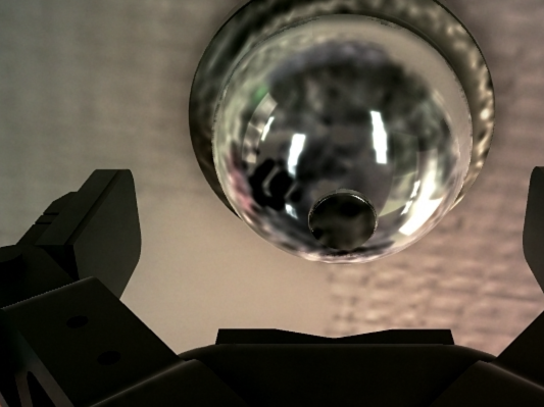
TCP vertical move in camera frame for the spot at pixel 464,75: up
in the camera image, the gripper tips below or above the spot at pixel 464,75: below
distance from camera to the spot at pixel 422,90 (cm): 15.4
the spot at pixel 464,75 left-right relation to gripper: right
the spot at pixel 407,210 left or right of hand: right
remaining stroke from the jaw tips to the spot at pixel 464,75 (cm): 3.3
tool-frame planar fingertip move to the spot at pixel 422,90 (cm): 2.1 right, 2.2 up
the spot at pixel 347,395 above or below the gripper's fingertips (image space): below
